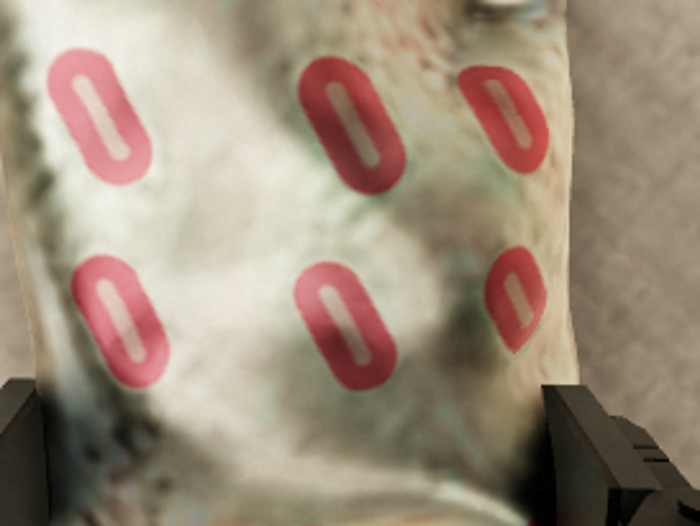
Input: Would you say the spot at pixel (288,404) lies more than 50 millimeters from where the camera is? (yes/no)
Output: yes
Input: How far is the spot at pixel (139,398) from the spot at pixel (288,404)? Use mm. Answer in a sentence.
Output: The distance of the spot at pixel (139,398) from the spot at pixel (288,404) is about 20 millimeters.
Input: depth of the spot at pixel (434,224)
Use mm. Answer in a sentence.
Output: The camera sees the spot at pixel (434,224) at a depth of 124 millimeters.
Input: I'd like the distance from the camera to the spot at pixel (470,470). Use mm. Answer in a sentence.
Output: Seen from the camera, the spot at pixel (470,470) lies at a depth of 132 millimeters.
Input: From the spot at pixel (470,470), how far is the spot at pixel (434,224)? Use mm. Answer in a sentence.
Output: A string stretched from the spot at pixel (470,470) to the spot at pixel (434,224) would measure 35 millimeters.
